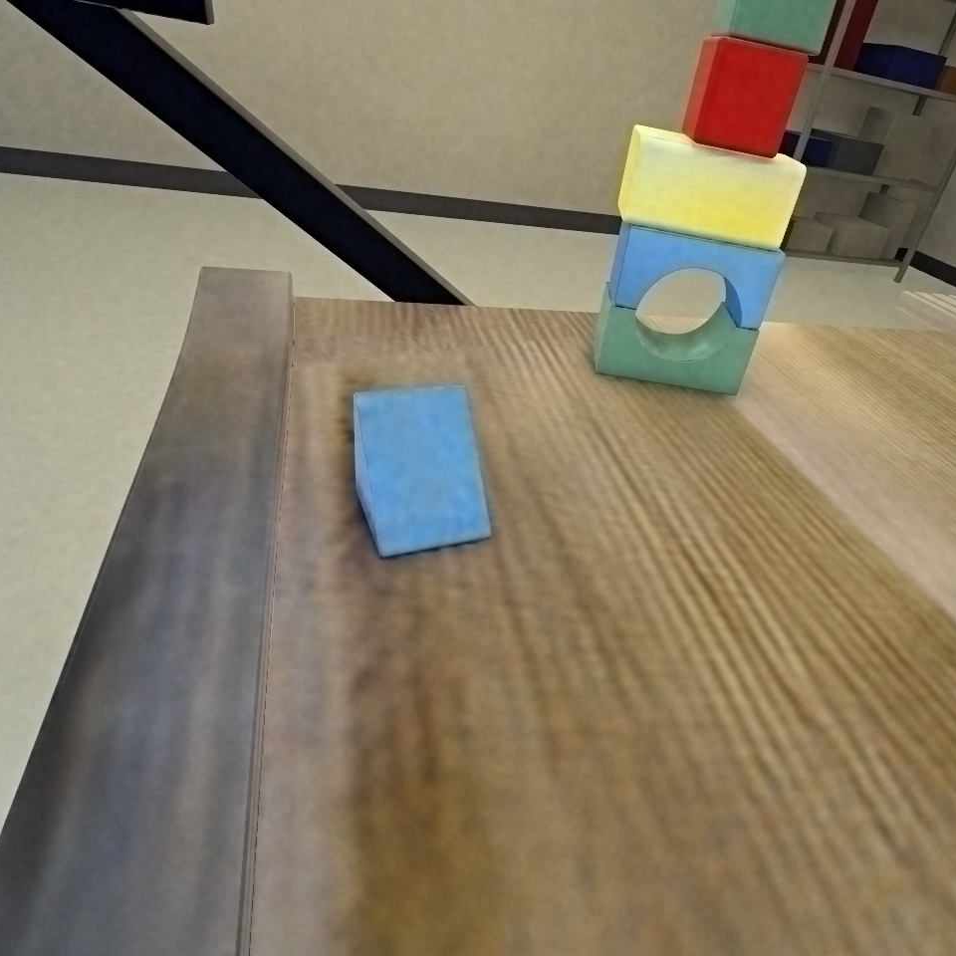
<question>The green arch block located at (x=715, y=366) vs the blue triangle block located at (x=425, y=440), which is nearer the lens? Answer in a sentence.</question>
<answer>Between the green arch block located at (x=715, y=366) and the blue triangle block located at (x=425, y=440), the one more in the foreground is the blue triangle block.</answer>
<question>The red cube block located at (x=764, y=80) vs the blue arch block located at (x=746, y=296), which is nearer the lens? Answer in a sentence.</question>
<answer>Between the red cube block located at (x=764, y=80) and the blue arch block located at (x=746, y=296), the one more in the foreground is the red cube block.</answer>
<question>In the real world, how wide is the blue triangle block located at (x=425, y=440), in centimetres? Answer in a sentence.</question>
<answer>The real-world width of the blue triangle block located at (x=425, y=440) is close to 3.2 centimeters.</answer>
